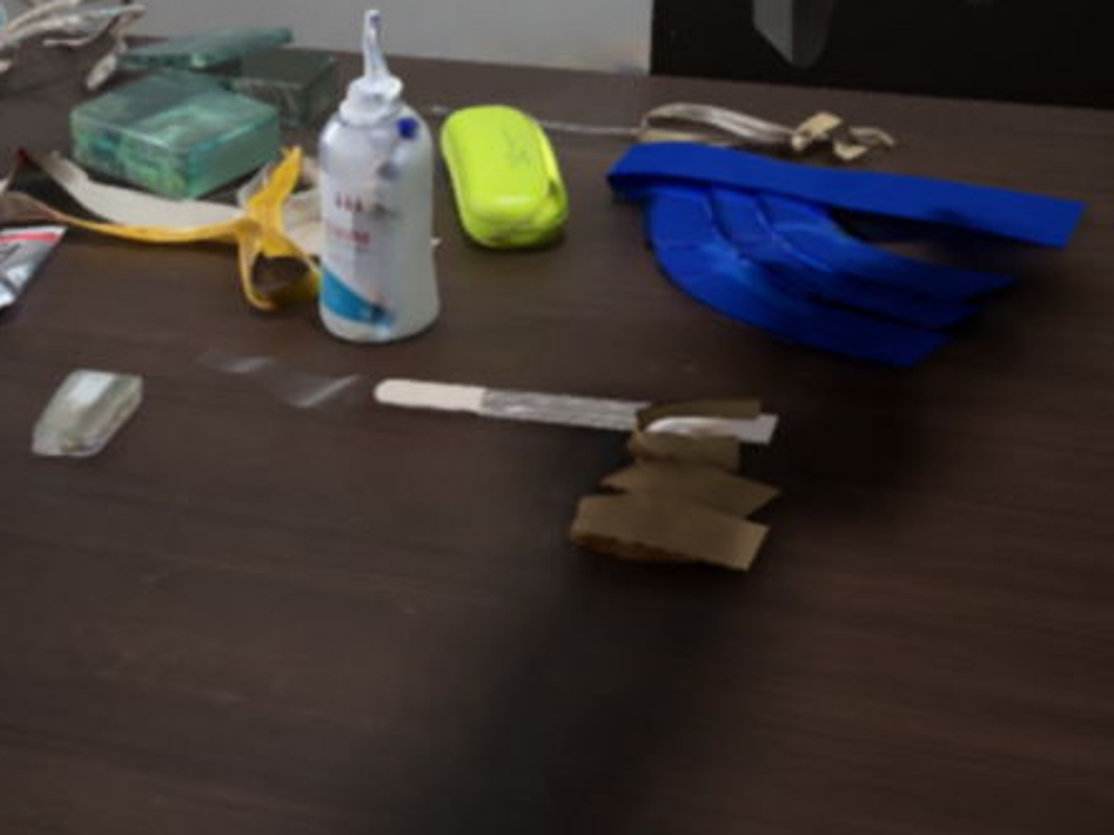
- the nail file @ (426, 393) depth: 84 centimetres.
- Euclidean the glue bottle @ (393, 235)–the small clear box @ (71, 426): 19 centimetres.
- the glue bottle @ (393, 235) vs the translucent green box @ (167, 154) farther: The translucent green box.
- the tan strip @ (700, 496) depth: 75 centimetres.
